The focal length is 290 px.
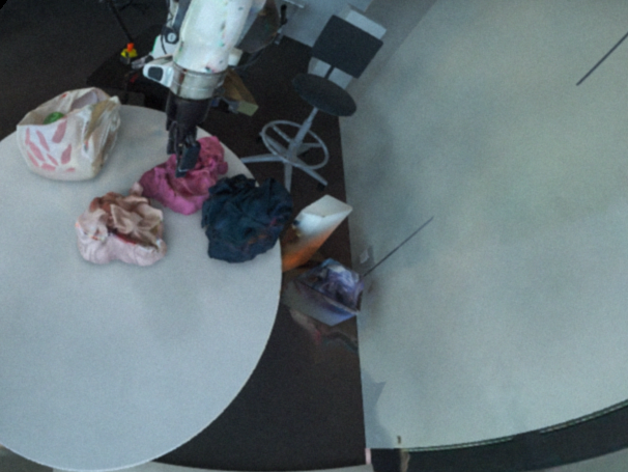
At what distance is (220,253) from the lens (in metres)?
0.623

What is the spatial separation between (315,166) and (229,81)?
1420 millimetres

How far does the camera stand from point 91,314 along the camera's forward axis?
1.433 feet

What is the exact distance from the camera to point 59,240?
470 millimetres

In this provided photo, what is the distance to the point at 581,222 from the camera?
1.983 ft

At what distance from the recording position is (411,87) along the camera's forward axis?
1.784 meters

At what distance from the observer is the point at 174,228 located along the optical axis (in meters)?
0.633

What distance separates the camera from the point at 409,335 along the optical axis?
3.917 ft

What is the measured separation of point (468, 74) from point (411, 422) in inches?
69.65

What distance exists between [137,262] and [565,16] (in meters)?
1.831

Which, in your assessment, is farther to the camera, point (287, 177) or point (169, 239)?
point (287, 177)

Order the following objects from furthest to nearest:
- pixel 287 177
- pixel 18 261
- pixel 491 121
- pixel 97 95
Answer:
pixel 287 177, pixel 491 121, pixel 97 95, pixel 18 261

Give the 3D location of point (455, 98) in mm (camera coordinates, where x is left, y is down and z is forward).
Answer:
(-752, -770, 1325)

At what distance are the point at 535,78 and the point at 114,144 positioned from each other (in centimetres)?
155.3

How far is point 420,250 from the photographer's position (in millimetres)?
1303

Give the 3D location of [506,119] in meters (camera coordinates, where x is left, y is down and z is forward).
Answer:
(-0.807, -0.515, 0.975)

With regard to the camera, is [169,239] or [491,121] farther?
[491,121]
